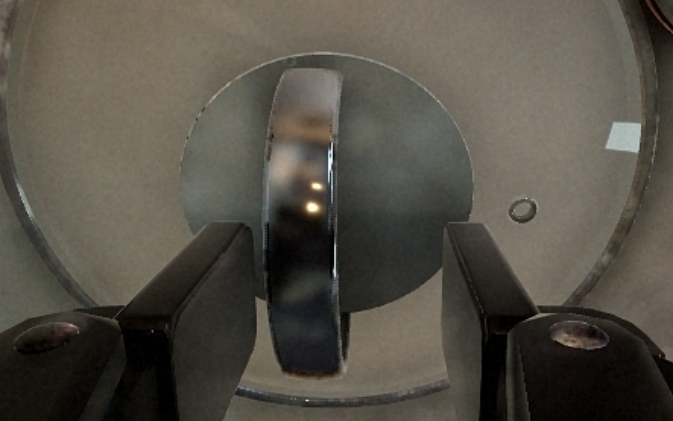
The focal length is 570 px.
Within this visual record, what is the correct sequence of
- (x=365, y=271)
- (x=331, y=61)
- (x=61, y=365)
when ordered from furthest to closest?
(x=365, y=271)
(x=331, y=61)
(x=61, y=365)

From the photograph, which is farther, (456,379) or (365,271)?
(365,271)

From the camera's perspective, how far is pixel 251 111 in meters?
0.129

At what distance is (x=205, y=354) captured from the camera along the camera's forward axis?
72 mm

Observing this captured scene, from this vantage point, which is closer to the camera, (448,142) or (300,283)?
(300,283)

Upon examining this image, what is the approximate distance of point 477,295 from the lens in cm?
6.4

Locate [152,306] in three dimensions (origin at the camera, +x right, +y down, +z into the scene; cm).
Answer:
(-1.9, 1.0, 6.4)

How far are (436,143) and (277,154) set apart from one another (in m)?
0.046

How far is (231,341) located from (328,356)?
0.098 feet

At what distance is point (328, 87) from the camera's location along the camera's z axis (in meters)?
0.113

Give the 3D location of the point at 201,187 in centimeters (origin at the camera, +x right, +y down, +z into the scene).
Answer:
(-3.2, -0.6, 14.0)

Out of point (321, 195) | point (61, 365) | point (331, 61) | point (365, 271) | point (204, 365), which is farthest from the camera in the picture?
point (365, 271)

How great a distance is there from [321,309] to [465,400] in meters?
0.038

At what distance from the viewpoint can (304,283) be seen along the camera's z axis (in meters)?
0.100

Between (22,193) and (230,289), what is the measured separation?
104mm

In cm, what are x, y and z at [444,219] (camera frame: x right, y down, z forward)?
(2.7, 0.2, 14.1)

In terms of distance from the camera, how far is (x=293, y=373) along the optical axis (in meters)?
0.116

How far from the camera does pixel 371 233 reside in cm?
14.2

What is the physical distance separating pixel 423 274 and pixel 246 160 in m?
0.054

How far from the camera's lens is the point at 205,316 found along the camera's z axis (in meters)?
0.072

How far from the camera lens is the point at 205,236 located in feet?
0.283

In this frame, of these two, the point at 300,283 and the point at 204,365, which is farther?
the point at 300,283

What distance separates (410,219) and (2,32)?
0.106 meters
